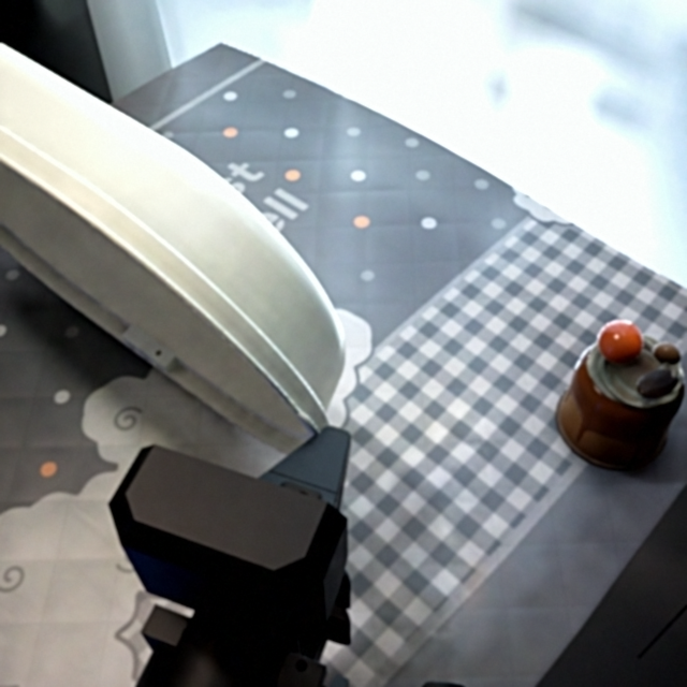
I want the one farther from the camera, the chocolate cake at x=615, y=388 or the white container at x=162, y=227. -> chocolate cake
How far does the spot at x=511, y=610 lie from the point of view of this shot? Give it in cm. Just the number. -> 40.0
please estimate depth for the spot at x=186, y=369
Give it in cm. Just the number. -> 48.2
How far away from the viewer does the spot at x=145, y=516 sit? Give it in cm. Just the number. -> 20.9
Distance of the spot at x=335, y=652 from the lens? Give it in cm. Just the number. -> 38.8
